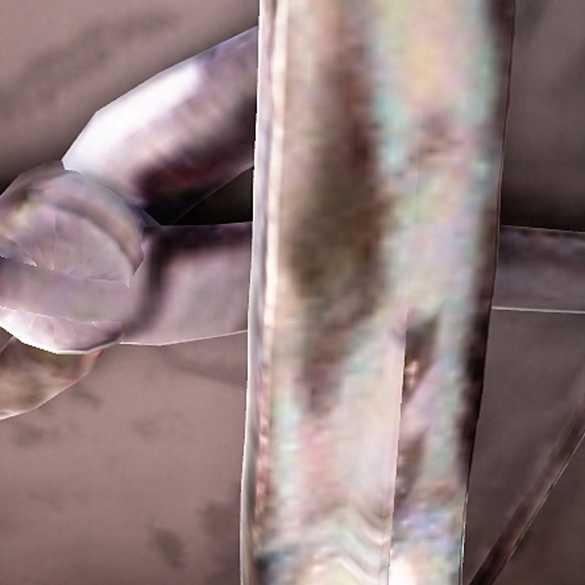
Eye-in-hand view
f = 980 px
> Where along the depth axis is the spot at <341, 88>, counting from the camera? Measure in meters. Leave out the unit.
0.085
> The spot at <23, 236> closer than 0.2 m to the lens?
yes
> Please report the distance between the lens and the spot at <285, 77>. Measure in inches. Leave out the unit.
3.3
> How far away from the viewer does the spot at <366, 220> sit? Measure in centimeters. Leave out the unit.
9.0
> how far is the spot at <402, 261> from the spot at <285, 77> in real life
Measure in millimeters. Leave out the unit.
21
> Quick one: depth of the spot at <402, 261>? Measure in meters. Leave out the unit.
0.092
